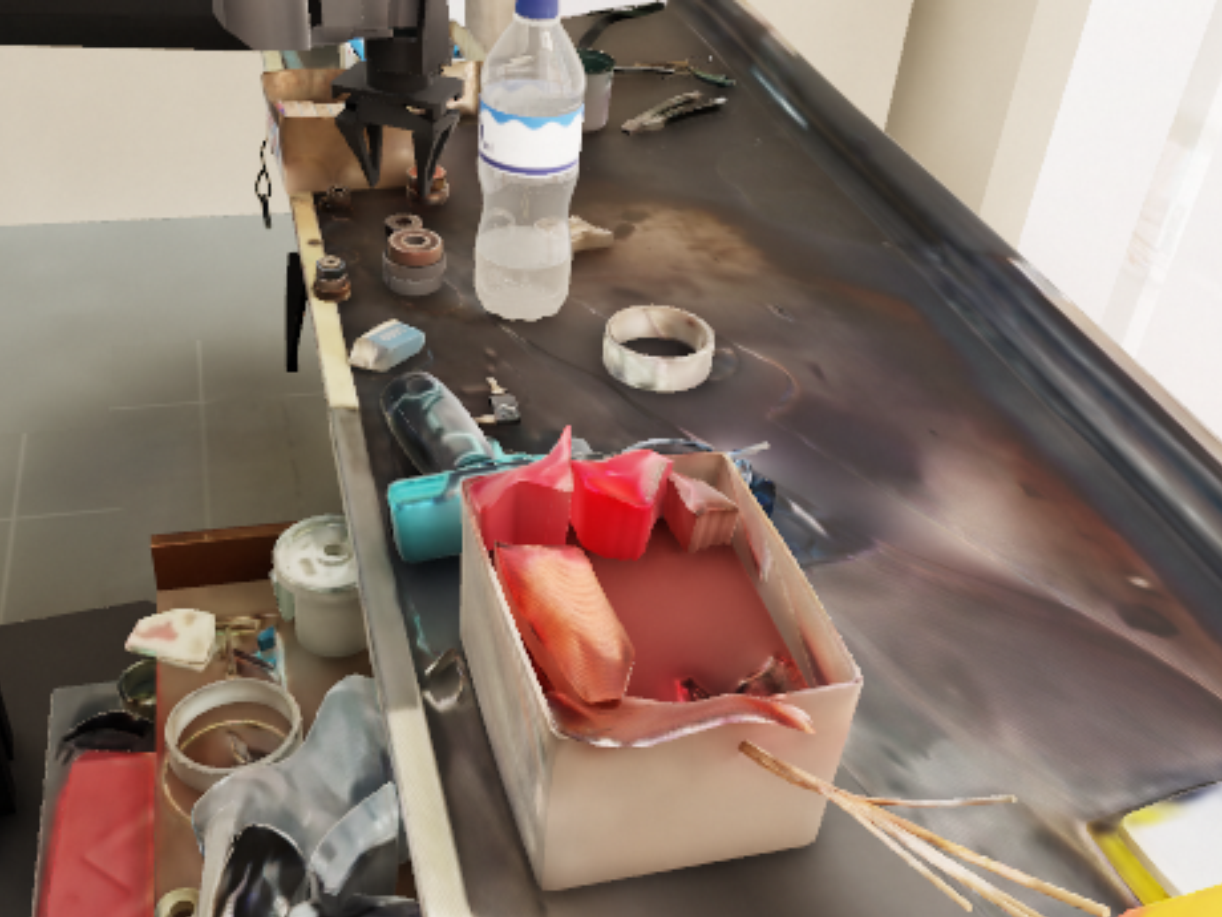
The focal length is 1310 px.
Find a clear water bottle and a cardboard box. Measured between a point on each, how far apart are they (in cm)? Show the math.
Clear water bottle: at (532, 237), depth ~ 106.0 cm
Cardboard box: at (628, 772), depth ~ 61.5 cm
Offset across the image ~ 34.8 cm
Depth offset = 106.0 - 61.5 = 44.5 cm
Total distance = sqrt(offset across the image**2 + depth offset**2) = sqrt(34.8**2 + 44.5**2) = 56.5 cm
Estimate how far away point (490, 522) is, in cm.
71.7
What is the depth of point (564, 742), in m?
0.590
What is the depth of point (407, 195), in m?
1.287
